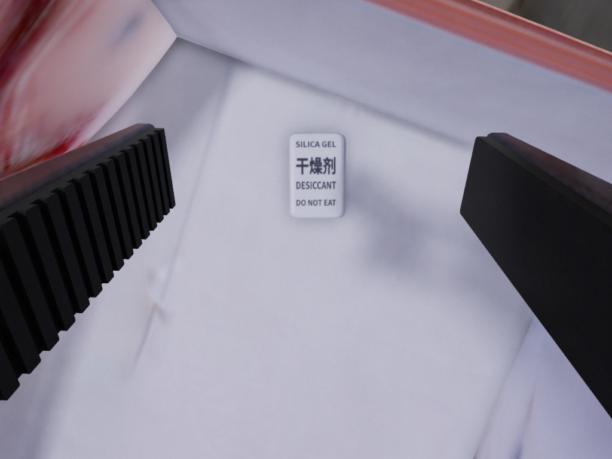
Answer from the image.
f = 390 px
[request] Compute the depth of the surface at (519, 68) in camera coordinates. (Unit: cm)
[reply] I'd estimate 11.2 centimetres.
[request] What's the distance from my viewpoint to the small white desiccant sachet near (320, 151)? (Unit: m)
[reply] 0.200 metres from the camera.
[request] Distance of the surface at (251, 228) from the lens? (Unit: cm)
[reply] About 20.8 centimetres from the camera.
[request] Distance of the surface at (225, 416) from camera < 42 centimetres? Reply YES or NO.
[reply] YES
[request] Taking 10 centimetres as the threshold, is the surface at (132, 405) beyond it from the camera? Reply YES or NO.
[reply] YES
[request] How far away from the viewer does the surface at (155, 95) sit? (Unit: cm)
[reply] About 20.2 centimetres.
